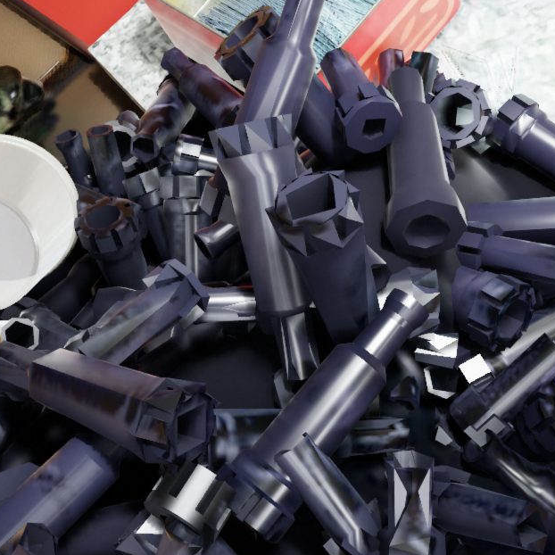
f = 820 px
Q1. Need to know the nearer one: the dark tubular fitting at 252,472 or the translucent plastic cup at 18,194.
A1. Should be the dark tubular fitting.

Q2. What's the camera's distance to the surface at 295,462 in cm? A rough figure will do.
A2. About 21 cm.

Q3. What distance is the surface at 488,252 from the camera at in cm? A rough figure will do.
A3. The camera is 27 cm from the surface at 488,252.

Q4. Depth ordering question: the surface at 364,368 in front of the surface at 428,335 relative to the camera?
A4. Yes.

